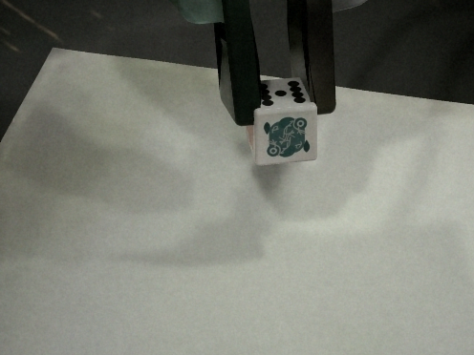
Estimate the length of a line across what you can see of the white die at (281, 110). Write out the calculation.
Physical size ≈ 2.1 cm
Edge pixels: (281, 79), (281, 163)
Apparent size = 163 − 79 = 84 px
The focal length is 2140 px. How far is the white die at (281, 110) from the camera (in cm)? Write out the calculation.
Depth = focal length × physical size ÷ apparent size = 2140 × 2.1 ÷ 84 = 53.5 cm
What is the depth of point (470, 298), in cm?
53.1
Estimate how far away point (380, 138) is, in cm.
58.2
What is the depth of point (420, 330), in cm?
52.1
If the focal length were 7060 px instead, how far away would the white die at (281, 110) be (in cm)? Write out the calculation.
Depth = focal length × physical size ÷ apparent size = 7060 × 2.1 ÷ 84 = 176.5 cm
